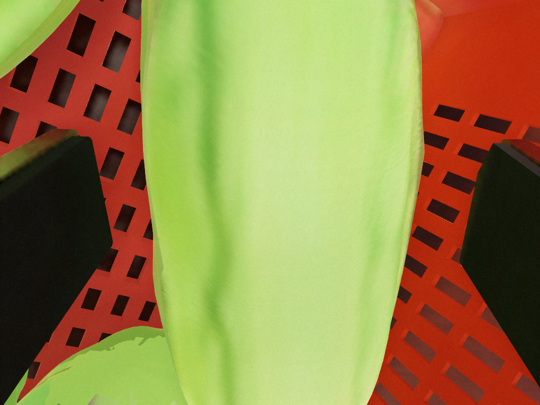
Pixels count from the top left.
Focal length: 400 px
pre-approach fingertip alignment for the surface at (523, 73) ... right by 5.2 cm / up by 1.8 cm
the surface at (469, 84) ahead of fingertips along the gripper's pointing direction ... 3.5 cm
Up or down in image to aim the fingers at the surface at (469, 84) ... up
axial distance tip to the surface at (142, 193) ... 1.9 cm
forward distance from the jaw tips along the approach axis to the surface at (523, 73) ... 2.7 cm
